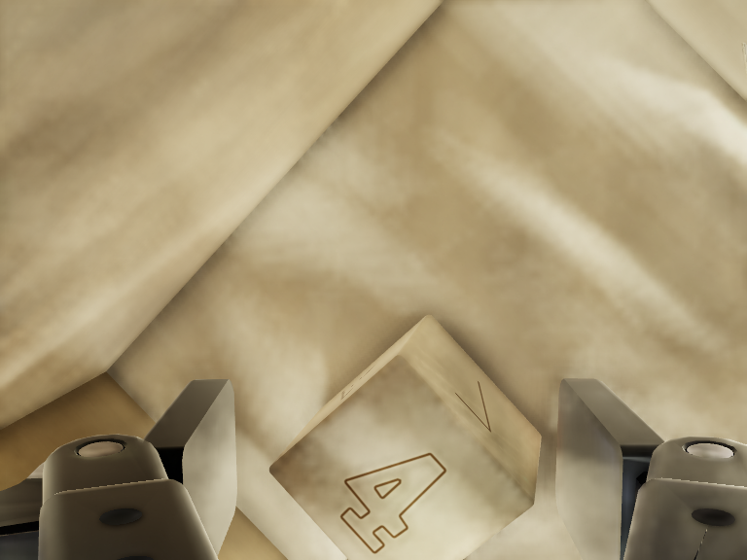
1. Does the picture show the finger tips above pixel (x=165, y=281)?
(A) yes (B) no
(B)
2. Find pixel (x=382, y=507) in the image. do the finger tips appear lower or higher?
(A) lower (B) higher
(B)
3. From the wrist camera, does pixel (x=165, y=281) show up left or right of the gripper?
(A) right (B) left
(B)
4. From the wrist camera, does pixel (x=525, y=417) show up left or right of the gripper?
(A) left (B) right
(B)
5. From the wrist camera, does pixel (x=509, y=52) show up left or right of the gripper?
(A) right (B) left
(A)
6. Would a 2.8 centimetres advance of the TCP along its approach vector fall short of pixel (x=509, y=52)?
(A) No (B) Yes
(A)
